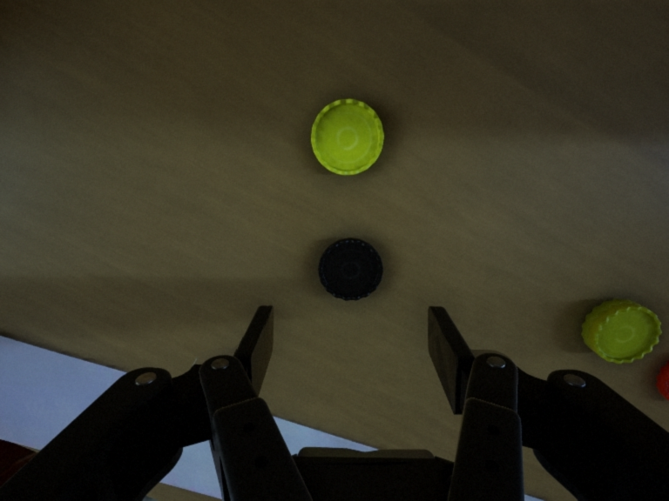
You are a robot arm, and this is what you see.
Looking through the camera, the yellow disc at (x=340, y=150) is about 6.0 in away.
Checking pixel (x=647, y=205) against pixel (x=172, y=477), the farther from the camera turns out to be pixel (x=172, y=477).
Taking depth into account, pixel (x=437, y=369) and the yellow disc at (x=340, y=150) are 3.9 in apart.
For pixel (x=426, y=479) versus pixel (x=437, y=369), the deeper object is pixel (x=437, y=369).
